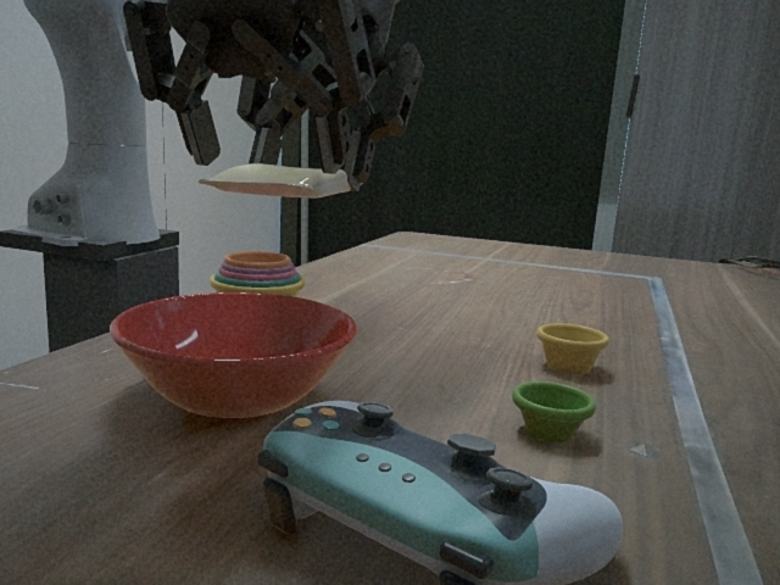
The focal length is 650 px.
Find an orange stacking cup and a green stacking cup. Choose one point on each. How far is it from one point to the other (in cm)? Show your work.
Orange stacking cup: at (254, 256), depth ≈ 61.8 cm
Green stacking cup: at (566, 407), depth ≈ 42.5 cm
Offset in the image plane ≈ 25.4 cm
Depth offset = 61.8 - 42.5 = 19.3 cm
Distance = √(offset in the image plane² + depth offset²) = √(25.4² + 19.3²) = 31.9 cm
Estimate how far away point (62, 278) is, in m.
0.958
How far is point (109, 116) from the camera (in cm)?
90.3
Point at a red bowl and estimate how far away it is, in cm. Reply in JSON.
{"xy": [297, 343], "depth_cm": 49.5}
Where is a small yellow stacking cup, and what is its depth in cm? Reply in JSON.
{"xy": [561, 347], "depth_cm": 51.4}
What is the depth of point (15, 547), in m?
0.282
